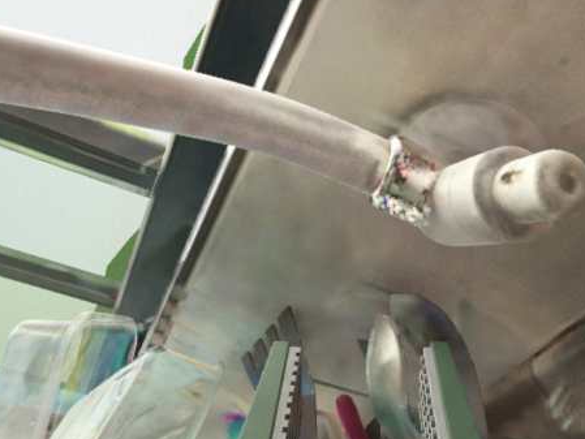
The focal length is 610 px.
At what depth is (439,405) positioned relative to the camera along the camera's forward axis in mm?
147

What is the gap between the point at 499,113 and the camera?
8.22 inches

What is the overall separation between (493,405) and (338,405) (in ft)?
0.369

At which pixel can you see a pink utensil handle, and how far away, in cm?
[349, 410], 31.5 cm

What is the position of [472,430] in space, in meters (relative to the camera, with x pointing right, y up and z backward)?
(0.041, -0.048, -0.138)

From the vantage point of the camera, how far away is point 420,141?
222 millimetres

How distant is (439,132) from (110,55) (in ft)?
0.375

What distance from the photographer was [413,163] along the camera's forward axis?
0.629ft

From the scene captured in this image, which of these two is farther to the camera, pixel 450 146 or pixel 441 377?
pixel 450 146

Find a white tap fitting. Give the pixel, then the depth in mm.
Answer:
(550, 192), 141 mm

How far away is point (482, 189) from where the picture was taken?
0.162 meters

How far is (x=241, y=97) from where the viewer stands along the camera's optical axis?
184 millimetres

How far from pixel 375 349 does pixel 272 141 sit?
0.354 feet

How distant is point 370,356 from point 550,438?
15.5 cm

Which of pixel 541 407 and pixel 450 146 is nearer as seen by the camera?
pixel 450 146

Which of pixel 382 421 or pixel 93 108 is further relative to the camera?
pixel 382 421

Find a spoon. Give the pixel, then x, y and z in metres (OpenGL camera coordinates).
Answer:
(381,364), at (0.037, -0.059, -0.250)

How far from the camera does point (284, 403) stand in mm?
153

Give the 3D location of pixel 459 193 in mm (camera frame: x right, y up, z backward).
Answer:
(48, 8, -171)

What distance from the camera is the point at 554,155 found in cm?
14.3
